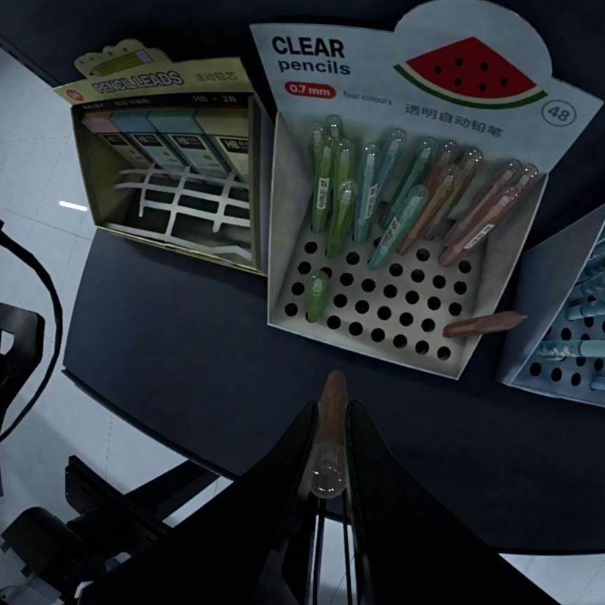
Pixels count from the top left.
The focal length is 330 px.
Operator: What is the depth gap between the gripper fingertips and the turquoise pencil at 364,172, along the approach direction only? Roughly is fine. Write numbers in words.
Robot: Eleven centimetres
Operator: Distance between end-effector fingertips and the green pencil at 321,193? Roughly is fine. Write numbers in words.
Robot: Fifteen centimetres
Operator: Operator question: how far should I jog the arm left/right and up/down to center on the turquoise pencil at 364,172? Roughly is fine. Write numbers in words.
Robot: Two centimetres right, six centimetres up
